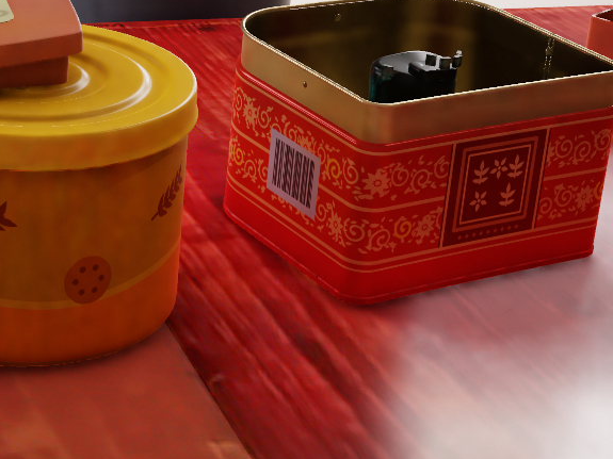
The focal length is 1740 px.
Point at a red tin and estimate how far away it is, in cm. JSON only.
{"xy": [347, 156], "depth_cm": 72.5}
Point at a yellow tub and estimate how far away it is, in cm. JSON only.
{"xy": [124, 87], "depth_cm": 68.4}
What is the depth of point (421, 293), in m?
0.76
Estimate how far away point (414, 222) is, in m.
0.74
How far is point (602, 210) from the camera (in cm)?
86.1
